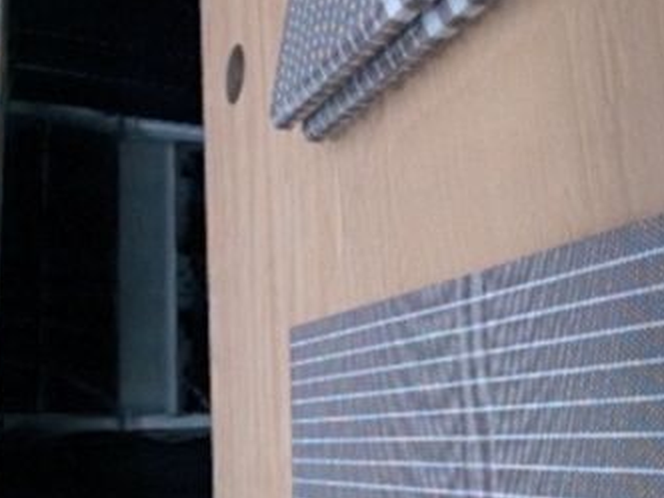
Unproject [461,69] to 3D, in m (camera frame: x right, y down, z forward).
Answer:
(0.064, -0.089, 0.453)

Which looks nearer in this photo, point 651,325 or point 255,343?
point 651,325

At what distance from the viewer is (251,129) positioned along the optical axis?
73.3 centimetres

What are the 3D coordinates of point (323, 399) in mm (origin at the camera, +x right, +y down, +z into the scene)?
(-5, 94, 575)

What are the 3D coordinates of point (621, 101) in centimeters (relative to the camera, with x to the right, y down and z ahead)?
(11.1, -5.7, 34.6)

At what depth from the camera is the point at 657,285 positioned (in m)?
0.314

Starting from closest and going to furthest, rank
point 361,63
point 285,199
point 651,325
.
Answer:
point 651,325, point 361,63, point 285,199

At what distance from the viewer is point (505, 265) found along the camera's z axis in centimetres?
40.4

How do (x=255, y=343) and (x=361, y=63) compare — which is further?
(x=255, y=343)

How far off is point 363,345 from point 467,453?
0.396 feet

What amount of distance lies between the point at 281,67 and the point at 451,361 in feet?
0.779

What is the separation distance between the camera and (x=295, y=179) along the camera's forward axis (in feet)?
2.110

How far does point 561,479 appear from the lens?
358 mm

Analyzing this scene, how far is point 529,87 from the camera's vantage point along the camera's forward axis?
401 mm

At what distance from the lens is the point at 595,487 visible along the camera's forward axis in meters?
0.339

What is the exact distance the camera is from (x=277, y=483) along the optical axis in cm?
64.3

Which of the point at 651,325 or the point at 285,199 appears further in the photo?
the point at 285,199

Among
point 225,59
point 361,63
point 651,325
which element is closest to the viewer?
point 651,325

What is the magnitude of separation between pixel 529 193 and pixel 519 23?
0.078 m

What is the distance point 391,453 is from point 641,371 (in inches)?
7.87

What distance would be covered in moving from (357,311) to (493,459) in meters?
0.156

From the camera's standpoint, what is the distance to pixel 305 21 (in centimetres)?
56.1

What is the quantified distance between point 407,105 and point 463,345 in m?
0.143
